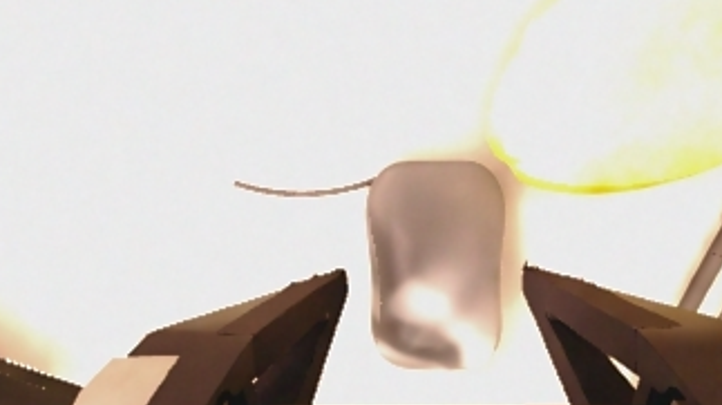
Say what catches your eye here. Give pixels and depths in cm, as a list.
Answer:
- mouse [448,287]: 15.9 cm
- desk cables [711,256]: 16.7 cm

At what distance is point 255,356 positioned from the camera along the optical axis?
0.09 m

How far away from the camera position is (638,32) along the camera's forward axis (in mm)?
127

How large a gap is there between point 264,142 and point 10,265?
147mm

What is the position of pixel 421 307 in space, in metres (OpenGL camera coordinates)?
(0.027, -0.042, -0.162)

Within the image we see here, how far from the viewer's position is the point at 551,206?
180mm

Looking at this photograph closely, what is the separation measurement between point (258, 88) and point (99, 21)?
2.78 inches

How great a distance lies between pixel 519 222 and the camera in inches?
7.24

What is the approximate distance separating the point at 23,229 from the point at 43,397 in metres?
0.10

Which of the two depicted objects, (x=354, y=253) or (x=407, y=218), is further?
(x=354, y=253)

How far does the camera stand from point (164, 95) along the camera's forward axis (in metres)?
0.20

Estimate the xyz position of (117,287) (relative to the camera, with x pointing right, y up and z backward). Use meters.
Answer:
(-0.117, -0.043, -0.223)

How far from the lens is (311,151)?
191mm

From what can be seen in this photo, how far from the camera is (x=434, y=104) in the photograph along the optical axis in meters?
0.18

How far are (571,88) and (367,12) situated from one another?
87 millimetres

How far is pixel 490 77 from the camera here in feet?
0.56

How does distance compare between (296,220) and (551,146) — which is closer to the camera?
(551,146)
